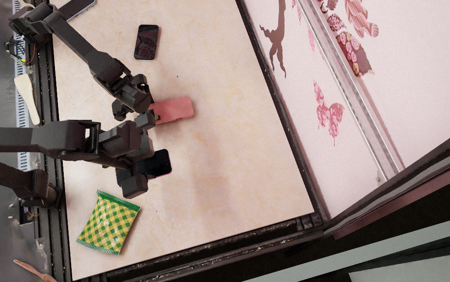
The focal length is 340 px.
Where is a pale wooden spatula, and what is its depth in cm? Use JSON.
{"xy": [23, 85], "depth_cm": 118.0}
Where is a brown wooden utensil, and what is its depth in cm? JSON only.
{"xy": [48, 278], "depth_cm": 93.0}
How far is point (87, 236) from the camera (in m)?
0.960
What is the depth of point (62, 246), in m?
0.979
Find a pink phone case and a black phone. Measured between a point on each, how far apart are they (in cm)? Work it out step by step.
Pink phone case: pixel (166, 109), depth ~ 112.1 cm
Black phone: pixel (142, 47), depth ~ 123.5 cm
Difference across the image ~ 25.5 cm
Depth difference = 123.5 - 112.1 = 11.4 cm
Straight-line distance = sqrt(difference across the image**2 + depth difference**2) = sqrt(25.5**2 + 11.4**2) = 27.9 cm
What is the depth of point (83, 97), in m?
1.167
